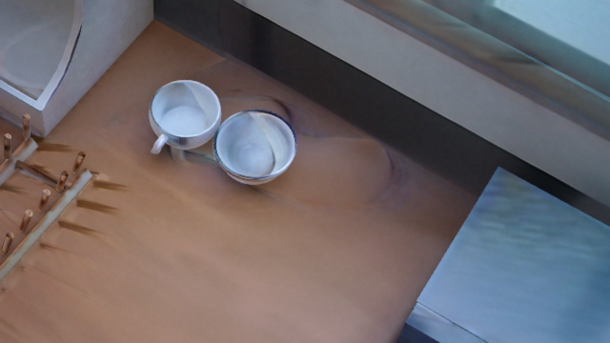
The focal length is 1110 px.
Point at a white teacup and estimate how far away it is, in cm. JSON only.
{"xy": [191, 108], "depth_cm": 169.4}
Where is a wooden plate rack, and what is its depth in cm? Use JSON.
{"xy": [10, 259], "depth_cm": 152.8}
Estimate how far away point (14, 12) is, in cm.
174.4
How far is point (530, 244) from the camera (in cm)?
138.7
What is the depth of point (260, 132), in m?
1.66
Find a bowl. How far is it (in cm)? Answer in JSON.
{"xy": [261, 154], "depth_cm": 165.0}
